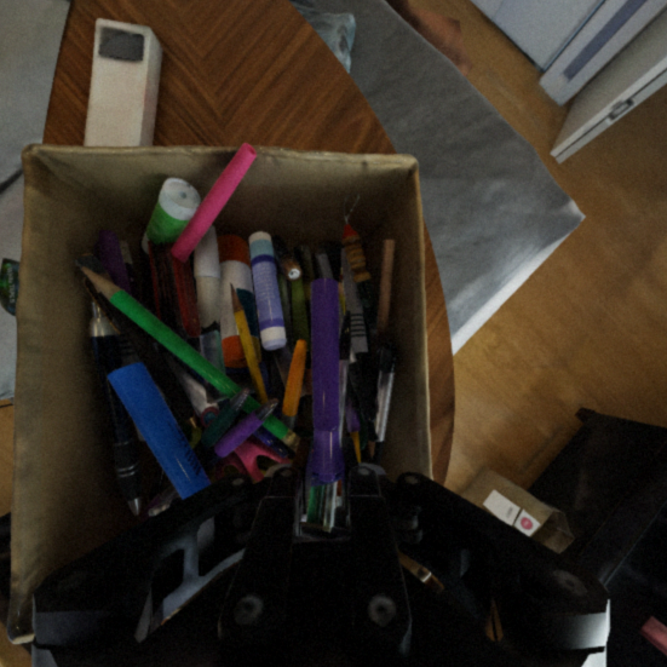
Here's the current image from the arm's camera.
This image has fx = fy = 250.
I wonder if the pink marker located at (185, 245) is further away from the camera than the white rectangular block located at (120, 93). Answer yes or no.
no

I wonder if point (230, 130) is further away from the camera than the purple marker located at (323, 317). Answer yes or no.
yes

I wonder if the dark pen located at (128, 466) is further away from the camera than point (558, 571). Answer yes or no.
yes

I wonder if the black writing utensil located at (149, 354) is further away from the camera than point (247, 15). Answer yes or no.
no

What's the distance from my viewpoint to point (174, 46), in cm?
24.3

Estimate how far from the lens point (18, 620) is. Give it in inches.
4.2

